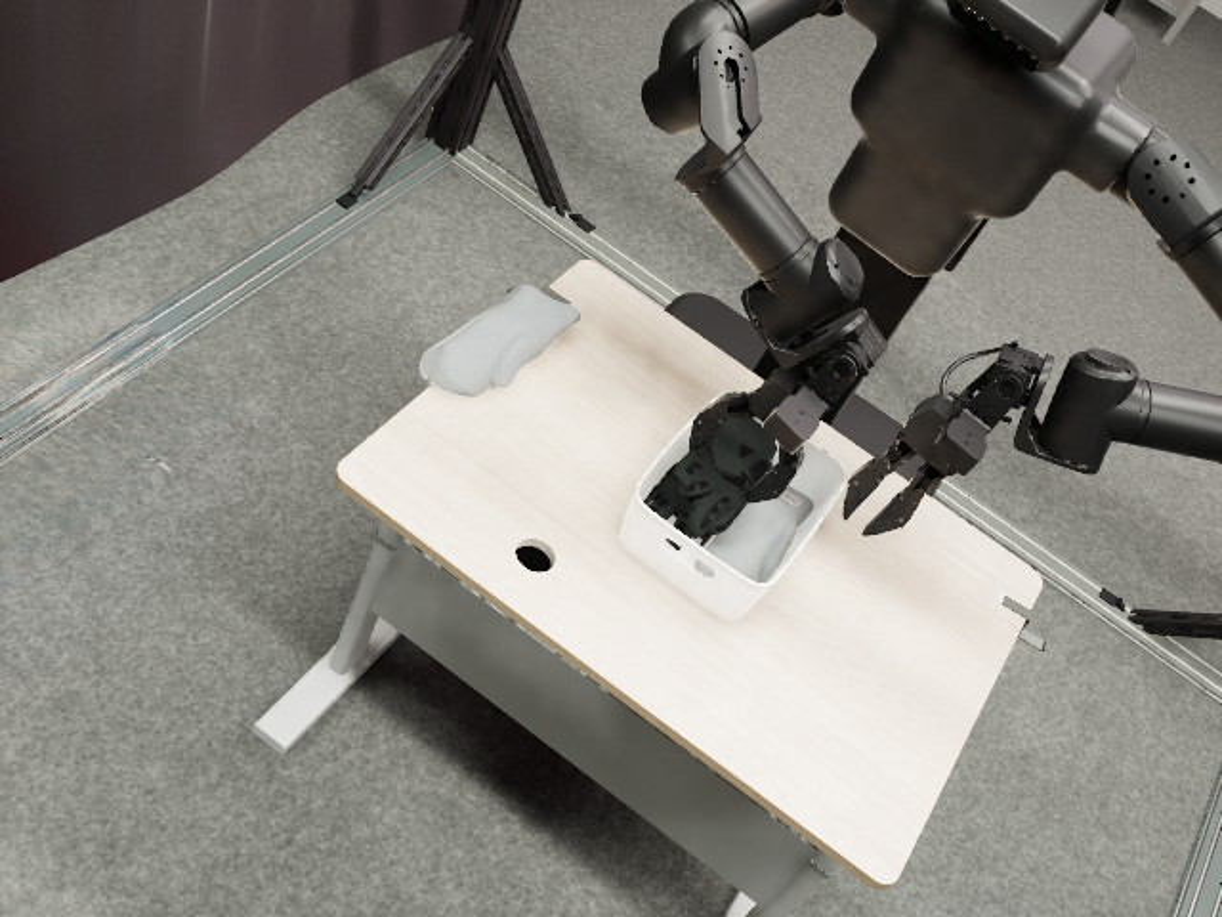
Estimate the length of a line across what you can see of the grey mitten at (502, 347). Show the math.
Real span ≈ 9.5 cm
Edges: (479, 313), (520, 372)
Apparent span = √((520 - 479)² + (372 - 313)²) = 72 px
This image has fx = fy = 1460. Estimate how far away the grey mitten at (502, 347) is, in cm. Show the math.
Distance = focal length × real span / apparent span = 1460 × 9.5 / 72 = 192.6 cm
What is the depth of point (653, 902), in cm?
221.0
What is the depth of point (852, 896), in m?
2.338
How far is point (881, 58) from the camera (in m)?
1.720
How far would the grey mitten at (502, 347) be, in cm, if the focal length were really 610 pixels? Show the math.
Distance = focal length × real span / apparent span = 610 × 9.5 / 72 = 80.5 cm
